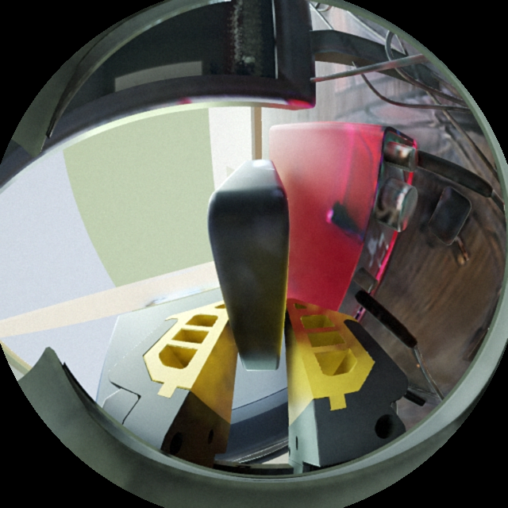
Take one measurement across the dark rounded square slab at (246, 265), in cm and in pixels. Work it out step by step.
True size ~ 2.0 cm
Endpoints: (214, 265), (288, 265)
Size in pixels = 288 - 214 = 74 px
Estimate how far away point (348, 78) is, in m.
0.078
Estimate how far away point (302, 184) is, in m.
0.110
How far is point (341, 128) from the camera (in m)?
0.067
